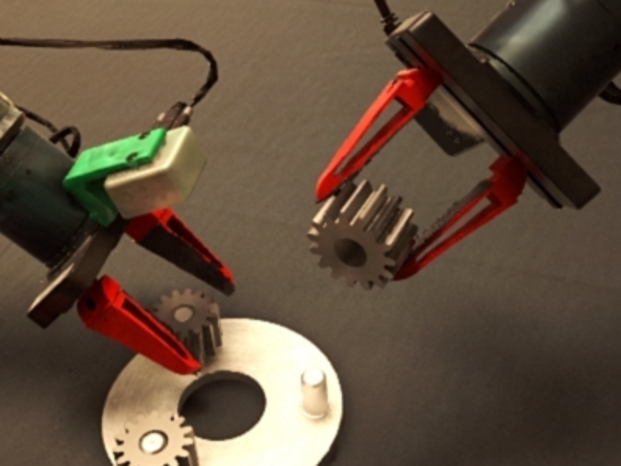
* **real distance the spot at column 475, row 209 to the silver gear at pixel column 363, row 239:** 0.296 metres.
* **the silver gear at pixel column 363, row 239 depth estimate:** 0.380 metres.
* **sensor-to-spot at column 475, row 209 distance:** 0.659 metres.
